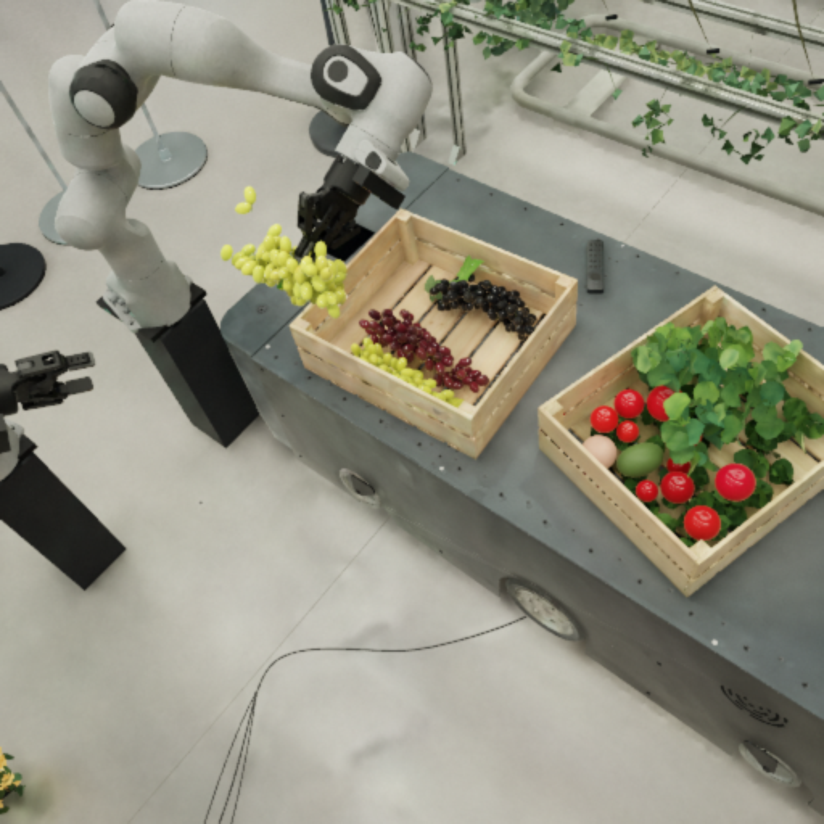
The stand at x=176, y=150 sits 3.0 meters from the camera.
From the lens, the red tomato at x=700, y=527 is about 1.4 meters away.
Taking depth into account, the stand at x=176, y=150 and the red tomato at x=700, y=527 are 2.4 meters apart.
